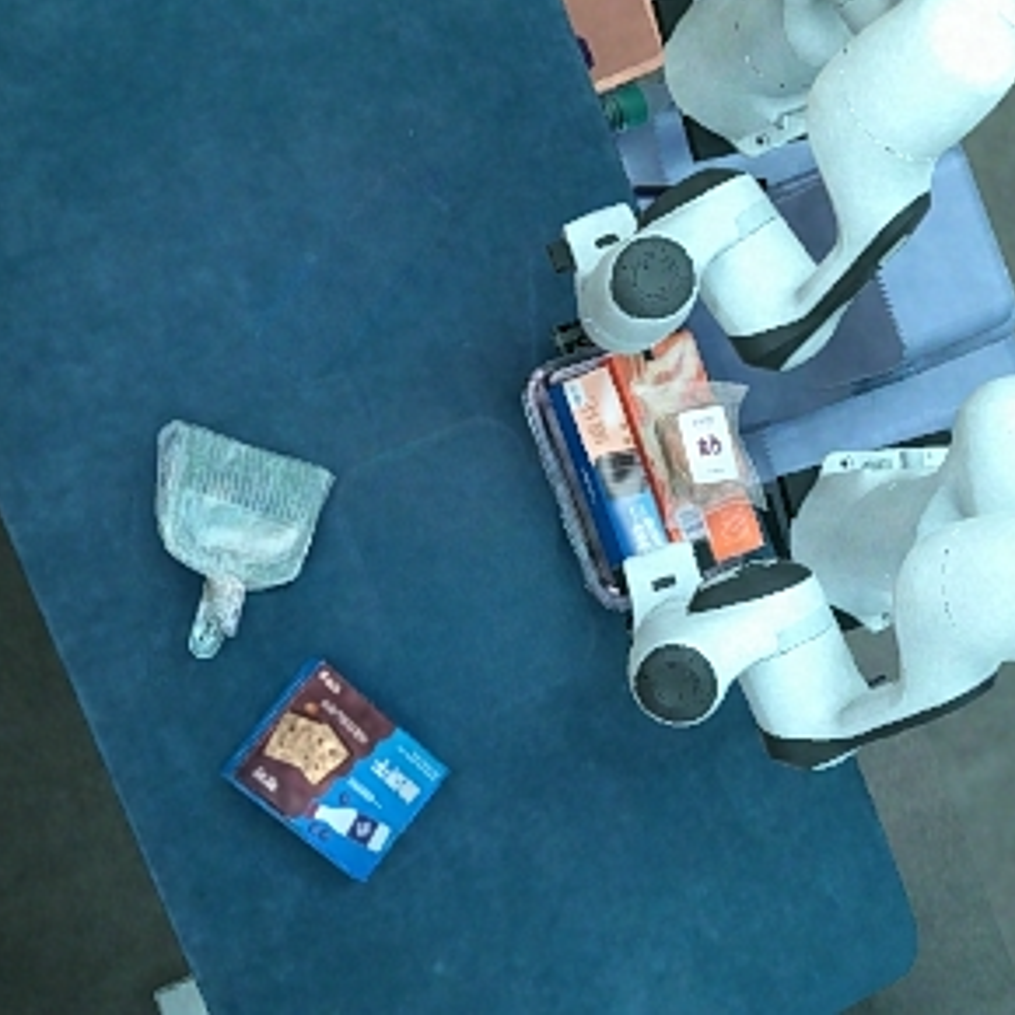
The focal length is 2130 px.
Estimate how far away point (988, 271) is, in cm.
224.6
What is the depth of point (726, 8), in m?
2.07
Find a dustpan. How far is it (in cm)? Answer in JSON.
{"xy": [225, 502], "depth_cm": 193.1}
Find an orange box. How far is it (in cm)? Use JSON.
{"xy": [666, 369], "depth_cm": 205.6}
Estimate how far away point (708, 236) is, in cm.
176.0
